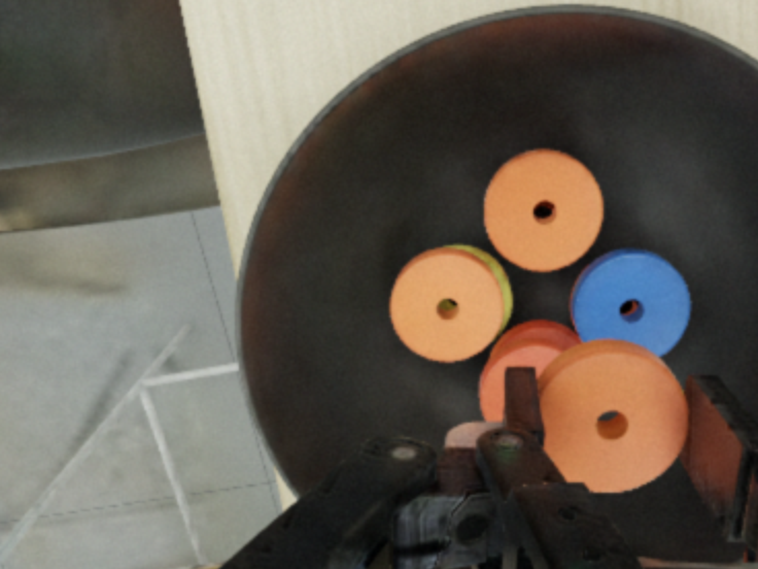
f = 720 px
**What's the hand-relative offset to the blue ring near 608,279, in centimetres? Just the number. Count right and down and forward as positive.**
[1.0, -1.6, 6.2]

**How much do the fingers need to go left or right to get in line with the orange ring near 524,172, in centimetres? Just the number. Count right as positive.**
-1.7

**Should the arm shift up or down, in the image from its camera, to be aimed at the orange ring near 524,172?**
up

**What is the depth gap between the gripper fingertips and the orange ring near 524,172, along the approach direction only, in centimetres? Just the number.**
6.1

